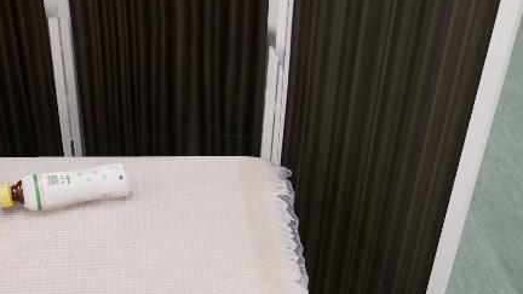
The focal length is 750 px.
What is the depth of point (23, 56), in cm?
167.6
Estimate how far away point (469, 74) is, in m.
1.26
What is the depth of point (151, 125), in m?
1.77
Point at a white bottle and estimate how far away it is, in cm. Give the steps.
Pixel: (56, 195)
Edge pixels: (12, 195), (129, 179)
Apparent size = √((129 - 12)² + (195 - 179)²) = 118 px
Actual size ≈ 20.1 cm
Distance from the camera = focal length × actual size / apparent size = 750 × 20.1 / 118 = 127.8 cm
